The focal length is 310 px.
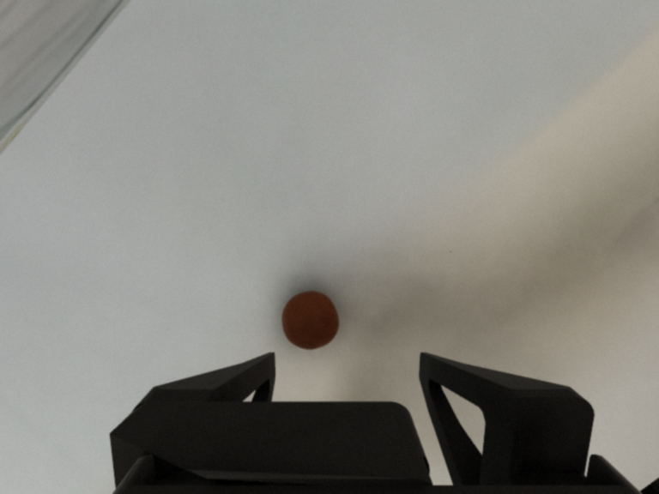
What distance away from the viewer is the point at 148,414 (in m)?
0.076

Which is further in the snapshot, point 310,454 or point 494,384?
point 494,384

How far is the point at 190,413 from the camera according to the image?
0.250 ft

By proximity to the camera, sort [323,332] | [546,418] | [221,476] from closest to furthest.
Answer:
[221,476] < [546,418] < [323,332]

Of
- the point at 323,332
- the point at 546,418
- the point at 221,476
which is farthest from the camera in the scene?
the point at 323,332

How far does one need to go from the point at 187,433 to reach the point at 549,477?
0.092 meters

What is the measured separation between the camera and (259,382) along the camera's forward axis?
0.126 metres

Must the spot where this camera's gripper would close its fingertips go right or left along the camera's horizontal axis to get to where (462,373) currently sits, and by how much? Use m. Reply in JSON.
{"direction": "right", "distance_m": 0.038}

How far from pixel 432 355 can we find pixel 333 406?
0.268 feet

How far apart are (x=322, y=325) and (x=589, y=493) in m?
0.159

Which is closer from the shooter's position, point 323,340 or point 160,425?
point 160,425

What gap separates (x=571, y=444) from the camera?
8.3 centimetres

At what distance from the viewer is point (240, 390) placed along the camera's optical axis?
10.4 centimetres

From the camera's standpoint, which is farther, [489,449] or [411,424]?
[489,449]

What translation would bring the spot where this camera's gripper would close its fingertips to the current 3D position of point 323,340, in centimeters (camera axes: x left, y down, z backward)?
(1.3, 0.3, -5.3)

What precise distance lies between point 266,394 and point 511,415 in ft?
0.321

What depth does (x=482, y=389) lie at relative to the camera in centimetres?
9.8

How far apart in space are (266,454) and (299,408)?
13 millimetres

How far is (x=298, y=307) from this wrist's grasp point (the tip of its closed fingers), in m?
0.063

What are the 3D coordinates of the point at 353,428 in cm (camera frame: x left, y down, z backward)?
(-0.6, 4.1, -7.2)

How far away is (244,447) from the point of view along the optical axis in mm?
69

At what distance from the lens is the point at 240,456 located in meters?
0.067

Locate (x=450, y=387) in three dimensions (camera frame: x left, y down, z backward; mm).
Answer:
(-46, 54, -120)

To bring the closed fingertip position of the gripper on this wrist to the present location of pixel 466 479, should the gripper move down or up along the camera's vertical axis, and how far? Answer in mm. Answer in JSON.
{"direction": "down", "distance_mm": 24}

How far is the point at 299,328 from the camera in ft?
0.679

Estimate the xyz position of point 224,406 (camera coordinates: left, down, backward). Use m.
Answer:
(0.026, 0.040, -0.078)

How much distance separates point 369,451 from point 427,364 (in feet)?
0.291
